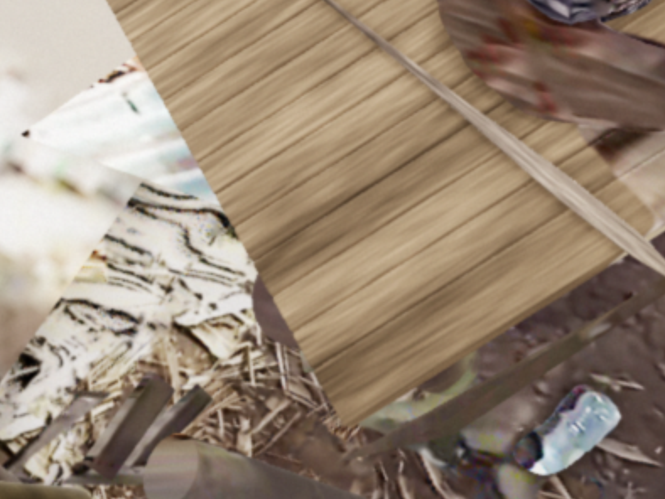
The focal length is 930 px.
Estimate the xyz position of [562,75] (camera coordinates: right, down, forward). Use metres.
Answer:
(0.218, -0.165, 0.876)

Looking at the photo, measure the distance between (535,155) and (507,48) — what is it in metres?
0.113

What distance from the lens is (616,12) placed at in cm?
88.2

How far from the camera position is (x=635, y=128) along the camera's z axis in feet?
2.787

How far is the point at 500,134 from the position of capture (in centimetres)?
88.1

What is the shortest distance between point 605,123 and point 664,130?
0.177ft

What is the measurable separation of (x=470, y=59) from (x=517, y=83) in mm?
53

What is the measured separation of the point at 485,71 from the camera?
35.40 inches

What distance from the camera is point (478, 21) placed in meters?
0.909

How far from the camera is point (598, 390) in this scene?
1387 millimetres

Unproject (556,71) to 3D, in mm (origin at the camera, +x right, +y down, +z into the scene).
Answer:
(212, -169, 879)

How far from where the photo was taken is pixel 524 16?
2.942 ft

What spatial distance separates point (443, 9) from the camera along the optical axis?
92.2 centimetres

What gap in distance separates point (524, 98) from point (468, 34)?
0.087m

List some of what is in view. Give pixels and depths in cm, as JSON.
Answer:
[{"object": "long wooden stick", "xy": [576, 201], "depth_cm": 84.2}, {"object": "plastic bottle", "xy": [567, 429], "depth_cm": 137.4}, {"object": "flat brown slab", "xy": [498, 16], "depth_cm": 90.4}]
